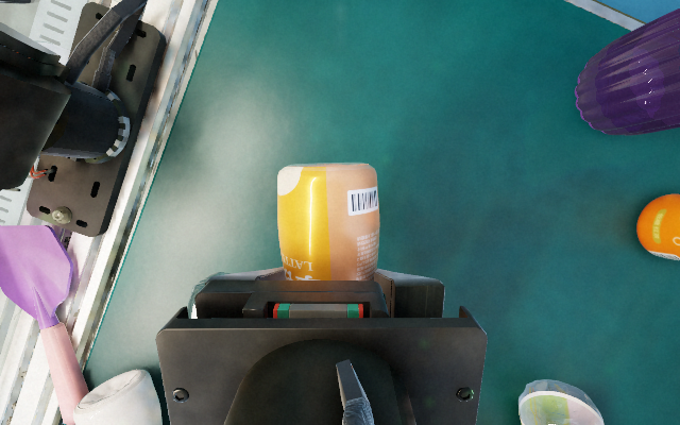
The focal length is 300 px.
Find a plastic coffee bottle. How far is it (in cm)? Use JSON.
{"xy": [341, 200], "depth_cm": 14.3}
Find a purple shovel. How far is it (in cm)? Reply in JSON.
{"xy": [31, 278], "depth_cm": 28.1}
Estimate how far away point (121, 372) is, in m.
0.301
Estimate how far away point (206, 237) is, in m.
0.289
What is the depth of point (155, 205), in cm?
28.6
